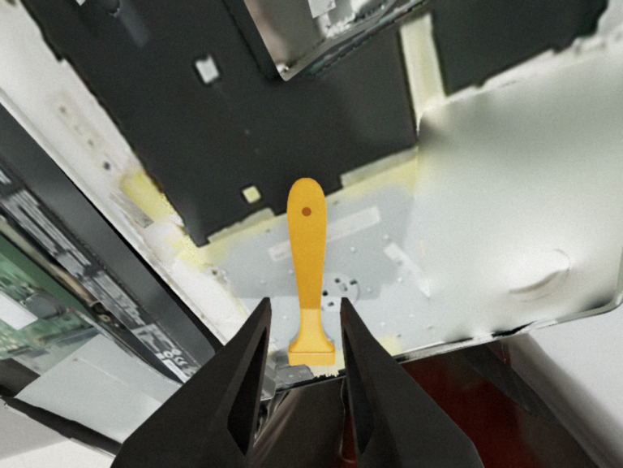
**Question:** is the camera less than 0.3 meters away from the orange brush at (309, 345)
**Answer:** yes

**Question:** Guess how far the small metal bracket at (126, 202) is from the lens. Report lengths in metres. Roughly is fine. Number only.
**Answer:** 0.11

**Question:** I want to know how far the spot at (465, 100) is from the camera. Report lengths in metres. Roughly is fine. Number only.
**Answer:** 0.09

